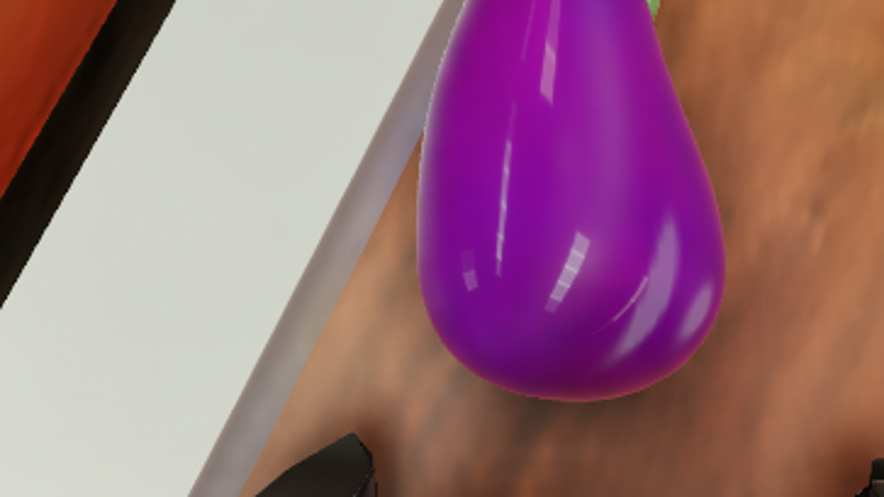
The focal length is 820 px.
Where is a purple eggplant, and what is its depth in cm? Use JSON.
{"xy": [595, 130], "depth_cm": 9.4}
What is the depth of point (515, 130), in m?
0.09
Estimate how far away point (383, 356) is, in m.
0.11
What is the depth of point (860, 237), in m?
0.11
